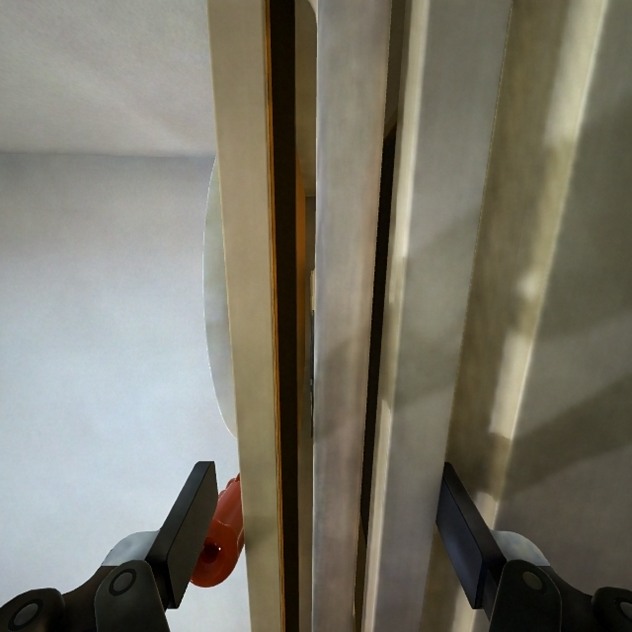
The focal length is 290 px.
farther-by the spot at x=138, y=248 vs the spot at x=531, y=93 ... 741 millimetres
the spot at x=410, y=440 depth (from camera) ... 99 millimetres
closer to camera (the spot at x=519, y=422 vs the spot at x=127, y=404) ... the spot at x=519, y=422
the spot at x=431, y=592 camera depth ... 134 millimetres
